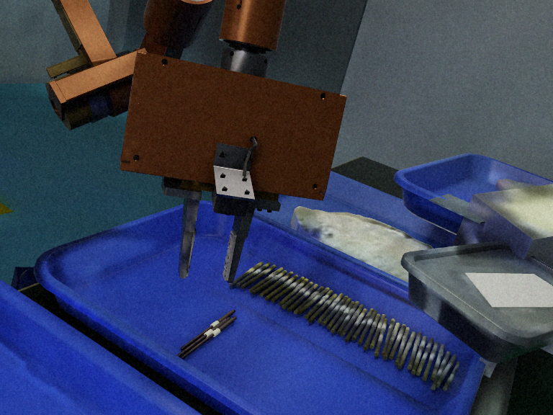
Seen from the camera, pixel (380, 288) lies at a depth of 62.3 centimetres.
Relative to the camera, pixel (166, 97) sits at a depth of 37.3 centimetres.
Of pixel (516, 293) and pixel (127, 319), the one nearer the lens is pixel (516, 293).
